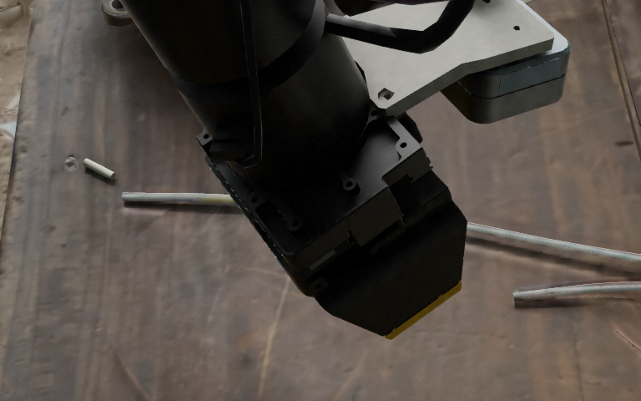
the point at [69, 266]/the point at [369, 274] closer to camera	the point at [369, 274]
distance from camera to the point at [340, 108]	17.7 in
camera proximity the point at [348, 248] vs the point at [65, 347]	the point at [348, 248]
